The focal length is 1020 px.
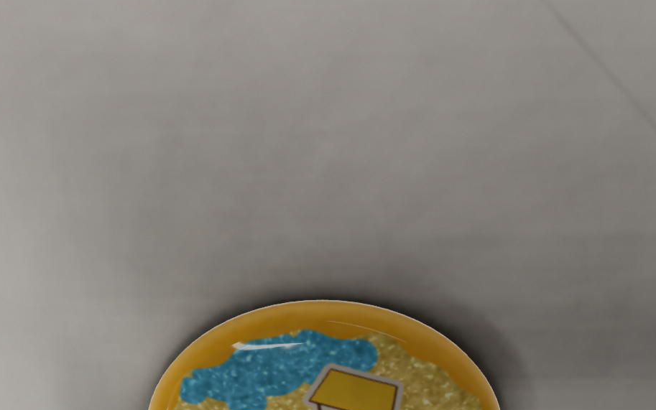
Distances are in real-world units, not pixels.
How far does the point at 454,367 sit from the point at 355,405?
0.012 metres

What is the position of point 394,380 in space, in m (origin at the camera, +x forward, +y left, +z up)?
(0.116, -0.008, -0.020)

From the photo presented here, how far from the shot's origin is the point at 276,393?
11.7 centimetres

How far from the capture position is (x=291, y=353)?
0.115 metres

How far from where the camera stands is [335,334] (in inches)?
4.48

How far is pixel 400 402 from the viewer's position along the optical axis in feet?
0.387

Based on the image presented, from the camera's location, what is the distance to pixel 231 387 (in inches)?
4.62

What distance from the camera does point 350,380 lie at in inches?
4.58

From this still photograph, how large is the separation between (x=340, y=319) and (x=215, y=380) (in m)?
0.016

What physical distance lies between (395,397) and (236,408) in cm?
1.8

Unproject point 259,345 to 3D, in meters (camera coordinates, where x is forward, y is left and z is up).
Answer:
(0.115, 0.008, -0.016)

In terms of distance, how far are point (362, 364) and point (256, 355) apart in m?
0.012

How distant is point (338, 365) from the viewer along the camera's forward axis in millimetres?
115

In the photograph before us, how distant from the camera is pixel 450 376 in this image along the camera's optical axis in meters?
0.117

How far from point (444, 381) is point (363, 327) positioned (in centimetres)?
1.2

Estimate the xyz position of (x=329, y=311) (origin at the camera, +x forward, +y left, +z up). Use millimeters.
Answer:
(114, 0, -12)

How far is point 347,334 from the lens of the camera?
0.114 metres
